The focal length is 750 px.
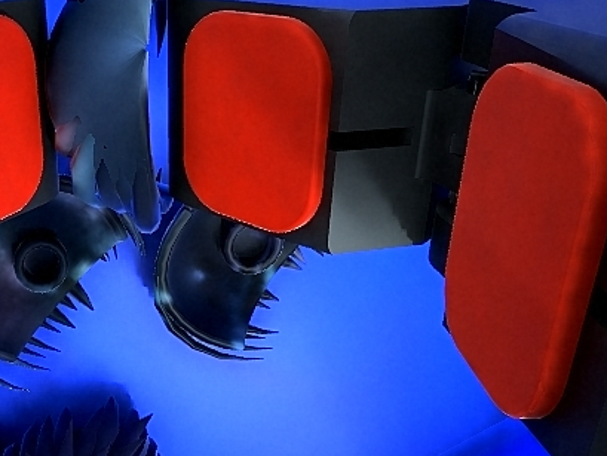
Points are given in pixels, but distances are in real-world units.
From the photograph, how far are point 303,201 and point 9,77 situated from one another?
5.4 centimetres

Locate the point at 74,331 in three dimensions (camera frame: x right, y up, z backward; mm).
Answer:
(-69, -31, -216)

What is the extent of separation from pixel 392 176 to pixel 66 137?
5.6 cm

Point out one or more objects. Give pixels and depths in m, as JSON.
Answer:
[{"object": "black back shell", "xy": [117, 118], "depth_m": 0.124}]

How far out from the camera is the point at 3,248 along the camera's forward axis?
0.646 feet

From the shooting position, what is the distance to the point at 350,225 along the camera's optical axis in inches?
4.89

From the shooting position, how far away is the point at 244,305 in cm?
22.6

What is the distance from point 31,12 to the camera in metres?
0.127

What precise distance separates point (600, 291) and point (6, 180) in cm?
9.3

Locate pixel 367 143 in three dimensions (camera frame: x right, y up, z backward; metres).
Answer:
(0.009, 0.013, -0.123)

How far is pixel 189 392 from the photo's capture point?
236 mm

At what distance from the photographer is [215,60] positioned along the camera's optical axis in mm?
125

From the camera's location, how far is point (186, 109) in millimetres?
132

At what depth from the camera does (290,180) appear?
122 mm
